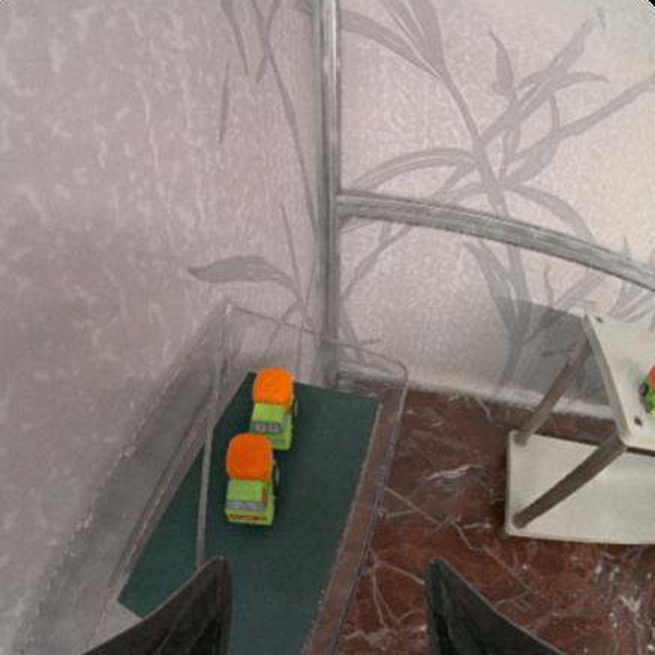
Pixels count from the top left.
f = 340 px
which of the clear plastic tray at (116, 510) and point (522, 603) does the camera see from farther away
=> Point (522, 603).
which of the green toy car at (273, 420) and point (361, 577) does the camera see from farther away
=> Point (361, 577).
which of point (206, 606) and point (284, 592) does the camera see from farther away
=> Point (284, 592).
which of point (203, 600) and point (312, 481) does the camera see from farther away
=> Point (312, 481).
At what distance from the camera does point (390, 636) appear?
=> 335 mm.
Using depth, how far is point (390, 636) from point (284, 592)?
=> 370 mm.
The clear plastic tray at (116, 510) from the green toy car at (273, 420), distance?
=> 115 mm.
